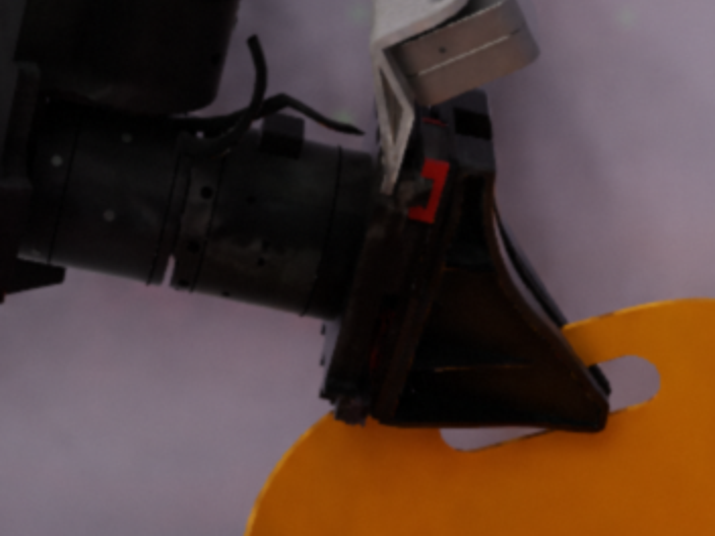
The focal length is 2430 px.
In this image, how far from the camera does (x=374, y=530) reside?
84.1 cm

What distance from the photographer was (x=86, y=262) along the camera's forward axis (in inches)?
30.52

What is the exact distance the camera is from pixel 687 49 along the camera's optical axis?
81.7 centimetres

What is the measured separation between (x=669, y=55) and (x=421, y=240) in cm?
12.1

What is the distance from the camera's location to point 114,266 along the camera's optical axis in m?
0.775

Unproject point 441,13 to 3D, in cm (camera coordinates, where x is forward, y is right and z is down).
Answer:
(71.7, 2.5, -7.5)

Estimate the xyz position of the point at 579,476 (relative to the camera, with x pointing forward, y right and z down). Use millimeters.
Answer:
(845, 77, 72)

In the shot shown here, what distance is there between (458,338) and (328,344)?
0.044m

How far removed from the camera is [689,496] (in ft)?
2.789

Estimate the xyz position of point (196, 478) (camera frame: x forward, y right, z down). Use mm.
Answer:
(954, -62, 81)

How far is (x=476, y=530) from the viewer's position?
2.808 feet

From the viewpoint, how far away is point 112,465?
37.57 inches

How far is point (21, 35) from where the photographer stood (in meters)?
0.730

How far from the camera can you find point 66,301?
2.978 feet
